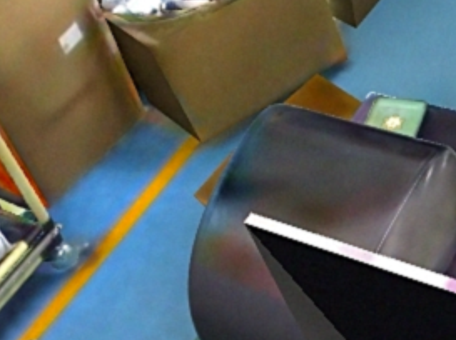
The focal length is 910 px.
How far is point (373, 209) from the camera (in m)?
0.869
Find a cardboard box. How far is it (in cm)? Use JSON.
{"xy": [228, 50], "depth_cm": 227.0}
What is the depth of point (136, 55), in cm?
231.8
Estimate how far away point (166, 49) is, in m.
2.186
